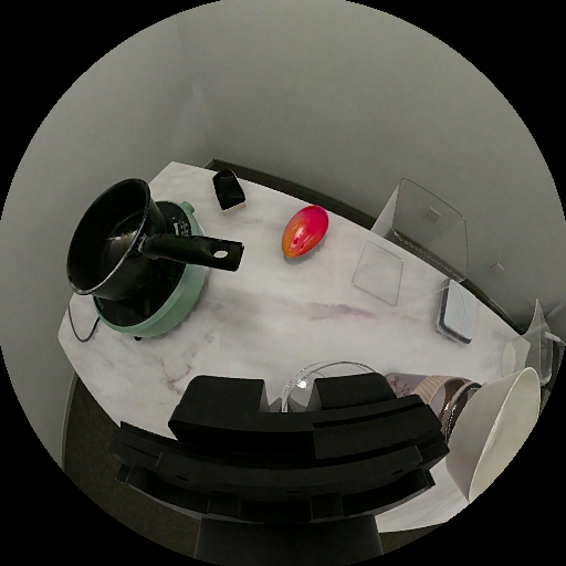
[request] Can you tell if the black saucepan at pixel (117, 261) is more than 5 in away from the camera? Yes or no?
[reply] Yes.
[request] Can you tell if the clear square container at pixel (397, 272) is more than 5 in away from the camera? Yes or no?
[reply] Yes.
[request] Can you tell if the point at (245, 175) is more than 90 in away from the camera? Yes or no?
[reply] No.
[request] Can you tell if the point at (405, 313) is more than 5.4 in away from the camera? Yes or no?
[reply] Yes.
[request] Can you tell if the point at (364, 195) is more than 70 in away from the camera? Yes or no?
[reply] No.
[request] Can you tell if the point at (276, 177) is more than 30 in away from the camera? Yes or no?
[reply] Yes.
